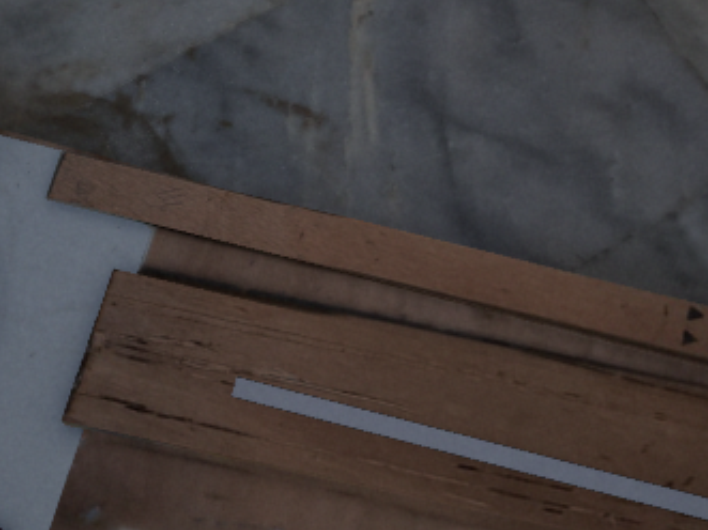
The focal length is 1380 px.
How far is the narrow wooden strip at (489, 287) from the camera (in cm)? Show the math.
Real span ≈ 4.9 cm
Endpoints: (484, 309), (498, 254)
Span in pixels = √((498 - 484)² + (309 - 254)²) = 57 px
Depth = focal length × real span / span in pixels = 1380 × 4.9 / 57 = 118.6 cm
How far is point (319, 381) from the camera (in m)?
1.104
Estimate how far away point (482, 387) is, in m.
1.099
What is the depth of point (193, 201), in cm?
117.9
